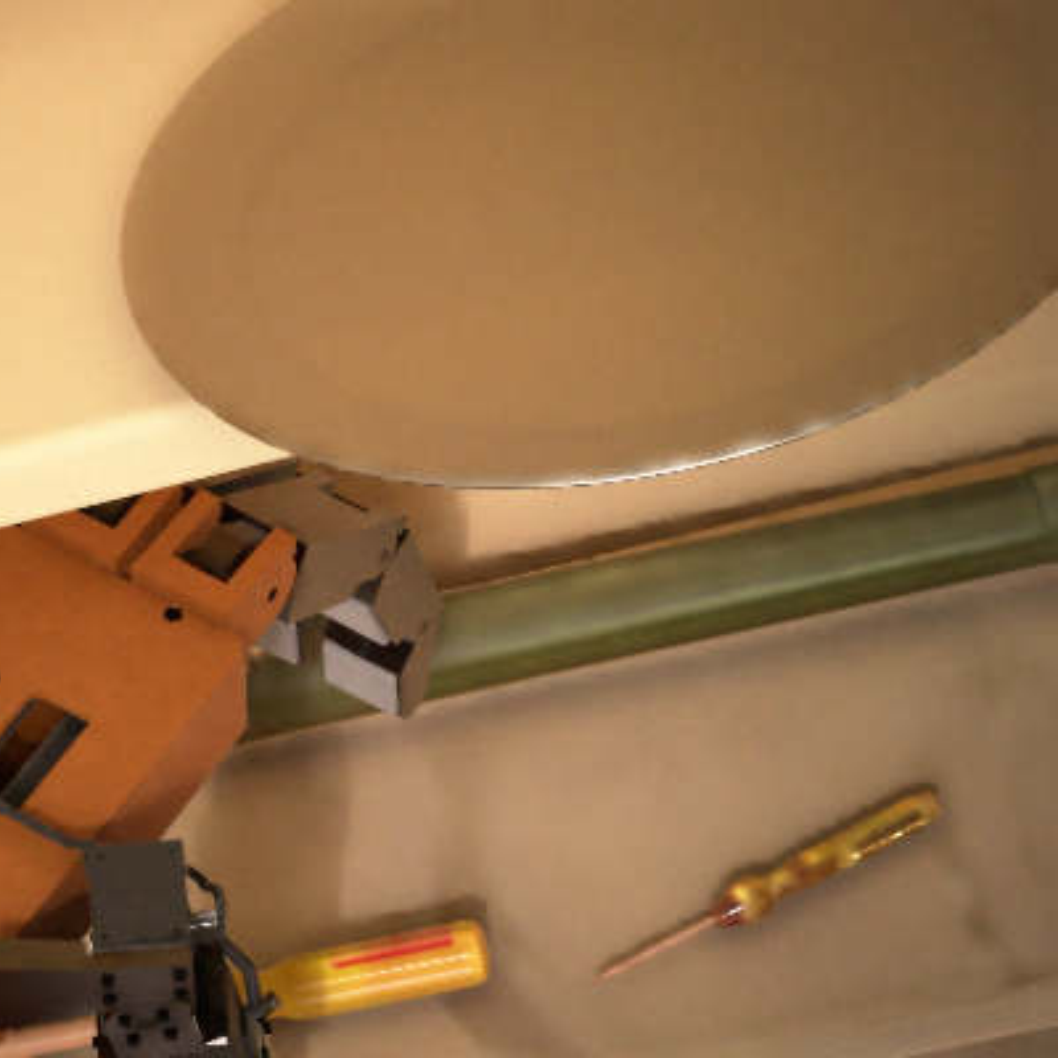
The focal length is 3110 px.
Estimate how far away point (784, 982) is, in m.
0.934
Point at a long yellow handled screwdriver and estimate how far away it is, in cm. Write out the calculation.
Location: (318, 990)
Opposite edges: (368, 939), (381, 1004)
Size in the image = √((381 - 368)² + (1004 - 939)²) = 66 px
Physical size ≈ 2.0 cm
Distance = focal length · physical size / size in the image = 3110 · 2.0 / 66 = 94.2 cm
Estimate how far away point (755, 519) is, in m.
1.086
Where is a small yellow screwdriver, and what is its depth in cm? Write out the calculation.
Location: (831, 858)
Opposite edges: (600, 974), (941, 804)
Size in the image = √((941 - 600)² + (974 - 804)²) = 381 px
Physical size ≈ 11.8 cm
Distance = focal length · physical size / size in the image = 3110 · 11.8 / 381 = 96.3 cm
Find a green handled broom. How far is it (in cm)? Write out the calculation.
Location: (628, 625)
Opposite edges: (727, 531), (750, 631)
Size in the image = √((750 - 727)² + (631 - 531)²) = 103 px
Physical size ≈ 3.4 cm
Distance = focal length · physical size / size in the image = 3110 · 3.4 / 103 = 102.7 cm
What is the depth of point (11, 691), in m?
0.810
